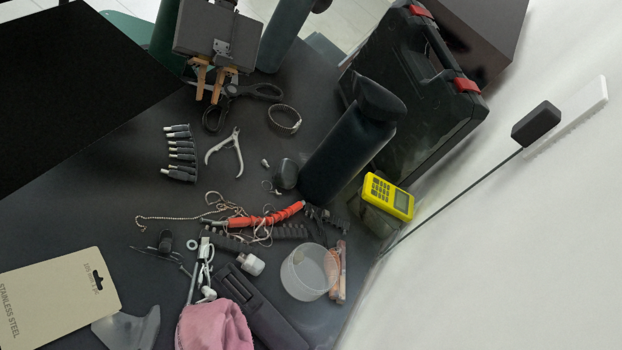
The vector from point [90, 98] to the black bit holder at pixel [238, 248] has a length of 723 millimeters.
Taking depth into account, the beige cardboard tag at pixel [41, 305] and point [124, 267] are 100 millimeters apart.
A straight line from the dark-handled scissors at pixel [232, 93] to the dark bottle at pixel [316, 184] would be 251 millimeters long.
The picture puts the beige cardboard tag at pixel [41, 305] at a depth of 503 millimeters.
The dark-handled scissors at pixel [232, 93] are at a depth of 840 millimeters.
